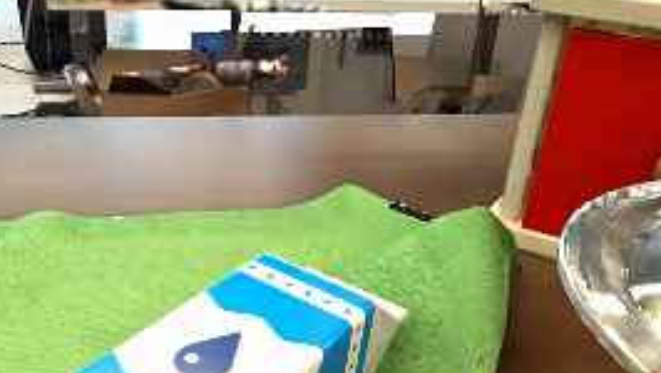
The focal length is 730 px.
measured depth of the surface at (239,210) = 342 mm
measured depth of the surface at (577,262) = 96 mm
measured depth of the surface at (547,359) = 256 mm
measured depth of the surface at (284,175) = 386 mm
